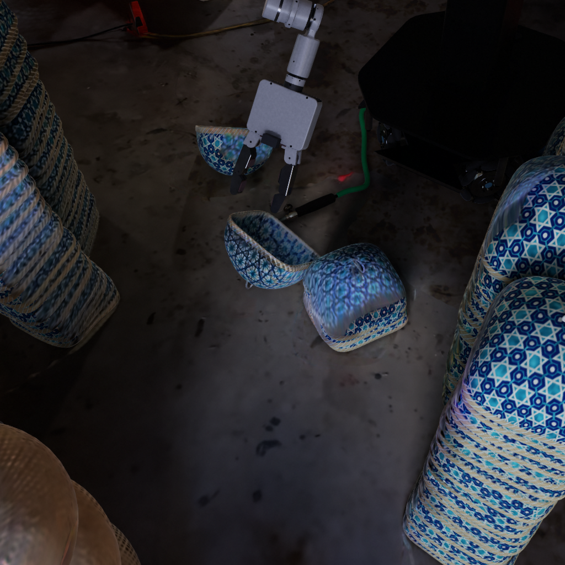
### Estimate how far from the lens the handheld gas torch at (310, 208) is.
2.01 metres.

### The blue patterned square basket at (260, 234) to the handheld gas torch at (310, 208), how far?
0.17 metres.

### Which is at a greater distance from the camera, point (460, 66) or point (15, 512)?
Point (460, 66).

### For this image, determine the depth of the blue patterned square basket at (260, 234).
1.94 metres.

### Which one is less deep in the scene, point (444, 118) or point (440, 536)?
Point (440, 536).

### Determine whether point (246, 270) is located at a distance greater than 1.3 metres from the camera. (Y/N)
Y.

